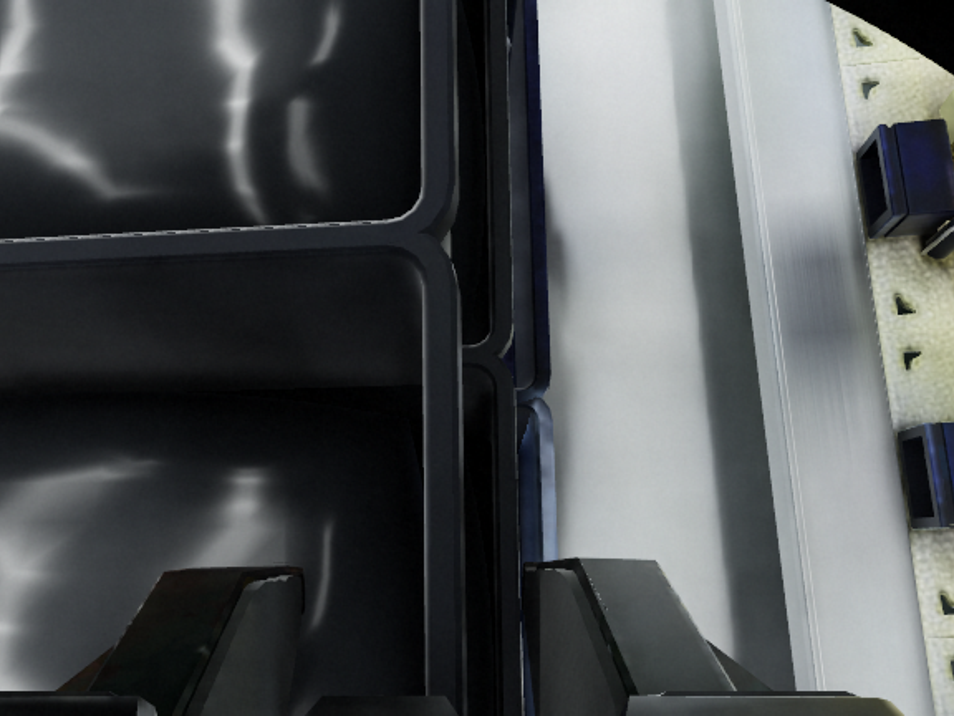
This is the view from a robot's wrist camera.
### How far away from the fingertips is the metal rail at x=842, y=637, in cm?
12.5 centimeters.

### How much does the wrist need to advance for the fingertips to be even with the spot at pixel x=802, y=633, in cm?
8.4 centimeters.

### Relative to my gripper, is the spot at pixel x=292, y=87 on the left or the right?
Left.

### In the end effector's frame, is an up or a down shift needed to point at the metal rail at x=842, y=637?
Down.

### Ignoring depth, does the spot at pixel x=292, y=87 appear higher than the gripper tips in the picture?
Yes.

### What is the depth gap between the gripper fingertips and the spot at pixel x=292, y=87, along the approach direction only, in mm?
33 millimeters.

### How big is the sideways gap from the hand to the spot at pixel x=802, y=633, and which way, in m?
Right: 0.080 meters.

